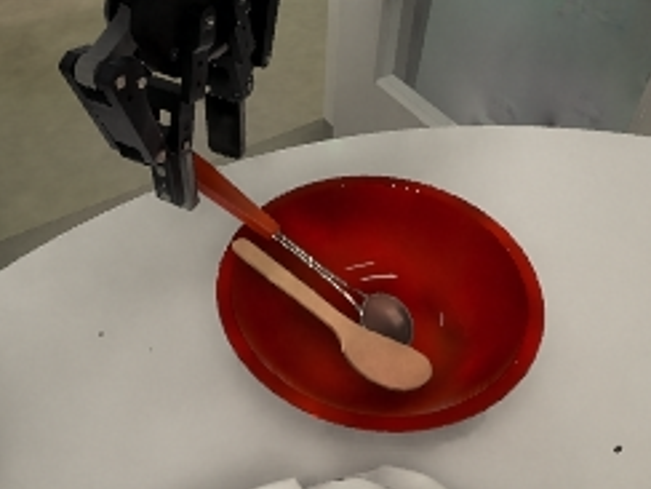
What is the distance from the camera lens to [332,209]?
1.312ft

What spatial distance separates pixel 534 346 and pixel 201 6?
0.697 feet

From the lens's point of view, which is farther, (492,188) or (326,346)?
(492,188)

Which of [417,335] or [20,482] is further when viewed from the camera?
[417,335]

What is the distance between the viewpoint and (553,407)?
0.366m

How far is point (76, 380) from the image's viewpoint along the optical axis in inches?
14.20

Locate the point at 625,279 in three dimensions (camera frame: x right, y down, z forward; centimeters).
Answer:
(17.7, 2.0, 42.8)

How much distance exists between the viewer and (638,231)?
45.6 cm

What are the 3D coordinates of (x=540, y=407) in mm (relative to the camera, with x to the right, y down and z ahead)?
(108, 84, 366)

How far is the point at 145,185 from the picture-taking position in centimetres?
151.6

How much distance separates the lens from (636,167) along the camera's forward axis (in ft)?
1.636

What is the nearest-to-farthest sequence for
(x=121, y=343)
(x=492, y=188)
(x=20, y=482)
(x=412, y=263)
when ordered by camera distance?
1. (x=20, y=482)
2. (x=121, y=343)
3. (x=412, y=263)
4. (x=492, y=188)

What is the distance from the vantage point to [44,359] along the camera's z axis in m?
0.369

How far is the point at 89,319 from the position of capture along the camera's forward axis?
38.9 cm

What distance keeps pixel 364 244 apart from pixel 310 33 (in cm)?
169.7

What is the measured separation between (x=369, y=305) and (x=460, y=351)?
5.4cm

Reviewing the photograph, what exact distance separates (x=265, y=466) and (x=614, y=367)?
0.644 feet
